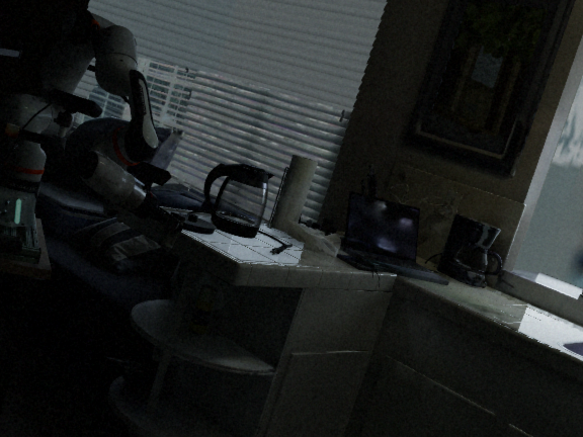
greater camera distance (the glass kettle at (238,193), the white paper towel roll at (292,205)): The white paper towel roll
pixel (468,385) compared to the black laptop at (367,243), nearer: Pixel (468,385)
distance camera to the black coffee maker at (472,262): 2.79 m
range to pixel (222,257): 1.97 m
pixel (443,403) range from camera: 2.34 m
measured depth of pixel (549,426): 2.12 m
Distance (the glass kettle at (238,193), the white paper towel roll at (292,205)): 0.40 m
